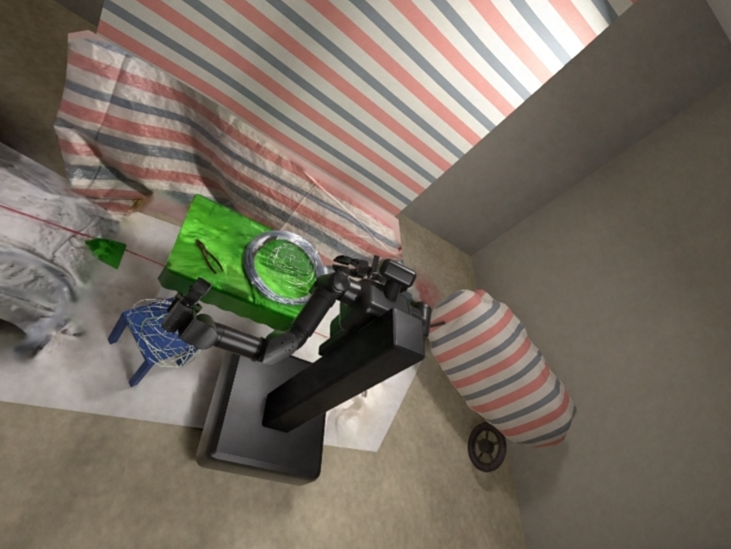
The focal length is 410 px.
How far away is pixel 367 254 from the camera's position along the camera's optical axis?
2752 millimetres

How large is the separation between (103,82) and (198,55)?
1.377 feet

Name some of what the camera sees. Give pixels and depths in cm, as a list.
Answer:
- green cloth (232, 283): 188.6 cm

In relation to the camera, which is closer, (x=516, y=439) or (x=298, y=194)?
(x=298, y=194)

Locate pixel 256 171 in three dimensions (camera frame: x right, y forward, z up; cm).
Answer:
(-60.2, 225.1, 57.0)

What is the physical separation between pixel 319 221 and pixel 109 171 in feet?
3.749

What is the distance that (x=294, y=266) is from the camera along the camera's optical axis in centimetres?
217.7

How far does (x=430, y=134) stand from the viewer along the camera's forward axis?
6.967 feet

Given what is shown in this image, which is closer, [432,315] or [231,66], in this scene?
[231,66]

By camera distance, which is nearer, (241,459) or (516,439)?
(241,459)

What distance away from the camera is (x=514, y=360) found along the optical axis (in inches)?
101.97

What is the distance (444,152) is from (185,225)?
4.488 ft

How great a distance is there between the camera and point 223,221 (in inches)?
80.15

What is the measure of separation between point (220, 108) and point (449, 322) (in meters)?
1.886

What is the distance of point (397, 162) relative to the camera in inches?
89.14

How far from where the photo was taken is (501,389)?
2.684 m

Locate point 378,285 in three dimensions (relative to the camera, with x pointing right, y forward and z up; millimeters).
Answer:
(52, 1617, -44)

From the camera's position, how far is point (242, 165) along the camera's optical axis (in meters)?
2.234
